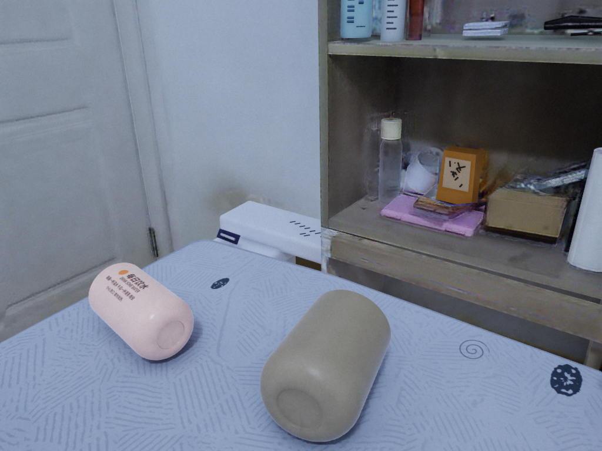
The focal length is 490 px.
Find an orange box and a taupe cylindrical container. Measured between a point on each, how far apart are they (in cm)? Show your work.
Orange box: at (461, 189), depth ≈ 94.0 cm
Taupe cylindrical container: at (343, 371), depth ≈ 33.7 cm
Offset across the image ≈ 32.5 cm
Depth offset = 94.0 − 33.7 = 60.3 cm
Straight-line distance = √(offset across the image² + depth offset²) = √(32.5² + 60.3²) = 68.5 cm
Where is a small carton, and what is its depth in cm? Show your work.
Pixel: (545, 214)
Opposite edges: (485, 204), (568, 222)
Size in the image = √((568 − 485)² + (222 − 204)²) = 85 px
Real size ≈ 13.9 cm
Depth = focal length × real size / size in the image = 490 × 13.9 / 85 = 80.1 cm
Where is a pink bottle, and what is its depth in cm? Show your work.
Pixel: (125, 307)
Opposite edges: (117, 334), (164, 286)
Size in the image = √((164 − 117)² + (334 − 286)²) = 67 px
Real size ≈ 5.8 cm
Depth = focal length × real size / size in the image = 490 × 5.8 / 67 = 42.4 cm
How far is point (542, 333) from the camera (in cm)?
104.3
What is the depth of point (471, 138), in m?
0.98
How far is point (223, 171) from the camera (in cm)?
159.5
